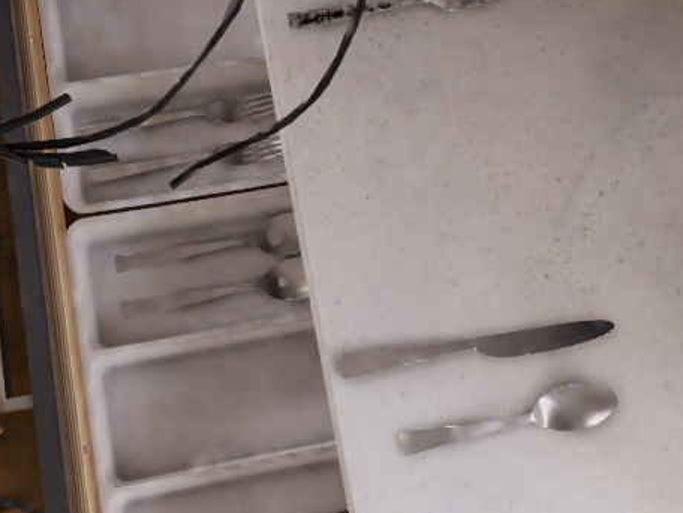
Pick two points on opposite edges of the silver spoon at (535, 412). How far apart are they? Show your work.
True size ≈ 17.7 cm
Edges: (400, 436), (618, 399)
Size in pixels = √((618 - 400)² + (436 - 399)²) = 221 px
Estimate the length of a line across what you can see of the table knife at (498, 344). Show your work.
True size ≈ 22.8 cm
Edges: (340, 367), (612, 329)
Size in pixels = √((612 - 340)² + (367 - 329)²) = 275 px
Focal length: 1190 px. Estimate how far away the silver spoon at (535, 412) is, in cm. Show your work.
Distance from the camera = focal length × true size / size in pixels = 1190 × 17.7 / 221 = 95.3 cm
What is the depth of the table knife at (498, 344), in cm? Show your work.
Distance from the camera = focal length × true size / size in pixels = 1190 × 22.8 / 275 = 98.7 cm
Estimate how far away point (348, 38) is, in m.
0.682
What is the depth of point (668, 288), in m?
0.996
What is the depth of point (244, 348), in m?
1.103
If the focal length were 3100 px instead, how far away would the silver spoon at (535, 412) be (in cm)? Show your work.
Distance from the camera = focal length × true size / size in pixels = 3100 × 17.7 / 221 = 248.3 cm
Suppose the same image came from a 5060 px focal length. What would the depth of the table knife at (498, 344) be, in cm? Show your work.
Distance from the camera = focal length × true size / size in pixels = 5060 × 22.8 / 275 = 419.5 cm
